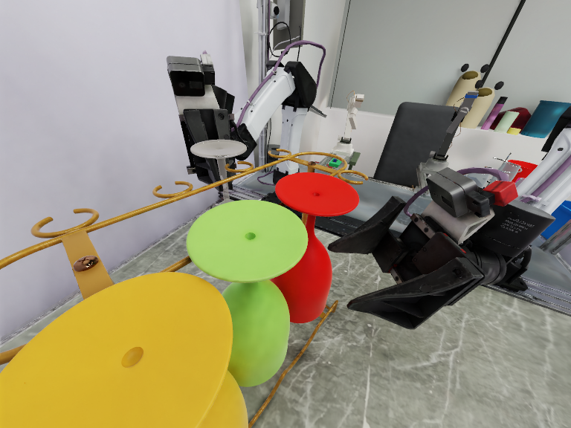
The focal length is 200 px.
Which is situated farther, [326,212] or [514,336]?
[514,336]

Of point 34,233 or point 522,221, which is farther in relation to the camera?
point 522,221

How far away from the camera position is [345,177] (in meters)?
1.075

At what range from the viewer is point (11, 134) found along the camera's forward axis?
326 mm

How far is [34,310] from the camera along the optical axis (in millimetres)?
412

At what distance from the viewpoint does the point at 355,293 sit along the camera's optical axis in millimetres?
487

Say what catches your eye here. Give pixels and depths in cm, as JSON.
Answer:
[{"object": "gold wine glass rack", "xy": [79, 258], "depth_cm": 11.4}, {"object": "green wine glass", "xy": [276, 244], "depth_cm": 12.4}, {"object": "clear wine glass", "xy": [224, 151], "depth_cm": 24.0}]

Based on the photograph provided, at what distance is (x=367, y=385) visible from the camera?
34.1 cm

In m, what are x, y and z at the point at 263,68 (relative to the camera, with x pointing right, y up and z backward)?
(-0.087, 0.577, -0.782)

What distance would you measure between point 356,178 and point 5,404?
114.3cm

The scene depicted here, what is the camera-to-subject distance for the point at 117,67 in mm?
426

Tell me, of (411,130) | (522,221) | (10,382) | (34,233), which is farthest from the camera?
(411,130)

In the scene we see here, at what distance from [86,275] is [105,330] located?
43 mm

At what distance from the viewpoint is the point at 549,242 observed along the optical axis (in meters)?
0.669

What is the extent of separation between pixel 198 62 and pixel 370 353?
560 millimetres

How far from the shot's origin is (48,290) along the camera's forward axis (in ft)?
1.390

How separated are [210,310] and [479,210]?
0.249 metres

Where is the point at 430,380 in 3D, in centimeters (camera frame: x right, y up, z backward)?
(26.1, -29.8, -35.4)
